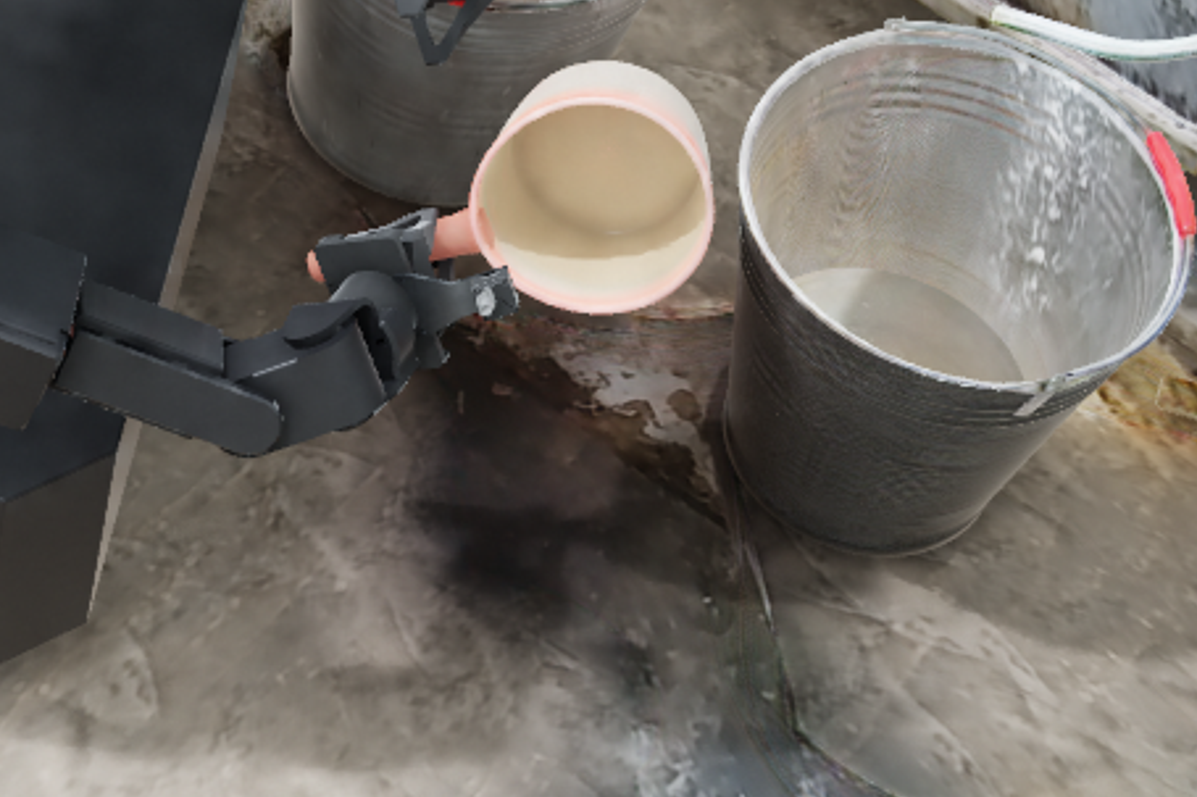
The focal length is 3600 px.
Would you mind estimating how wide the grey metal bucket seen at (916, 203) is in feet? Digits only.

1.3

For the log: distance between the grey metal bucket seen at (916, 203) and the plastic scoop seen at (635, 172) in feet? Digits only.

1.2

